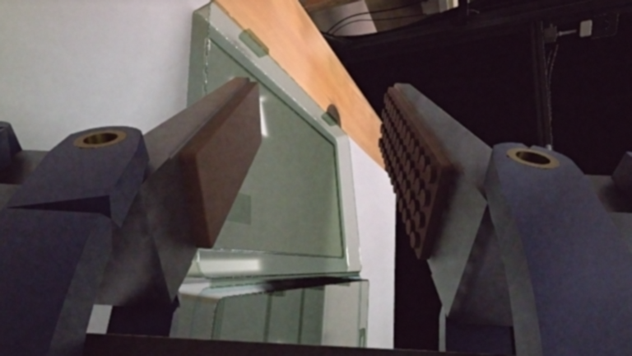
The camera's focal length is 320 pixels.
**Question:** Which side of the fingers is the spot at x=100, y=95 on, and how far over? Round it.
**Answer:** 0.08 meters to the left

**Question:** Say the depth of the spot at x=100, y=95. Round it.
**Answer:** around 0.12 meters

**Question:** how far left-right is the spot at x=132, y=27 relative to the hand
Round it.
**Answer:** 0.08 meters to the left

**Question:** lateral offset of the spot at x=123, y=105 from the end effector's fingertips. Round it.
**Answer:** 0.08 meters to the left

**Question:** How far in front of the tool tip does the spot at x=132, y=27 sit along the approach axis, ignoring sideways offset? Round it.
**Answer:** around 0.05 meters

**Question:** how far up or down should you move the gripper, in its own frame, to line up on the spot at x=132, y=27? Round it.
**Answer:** 0.02 meters up

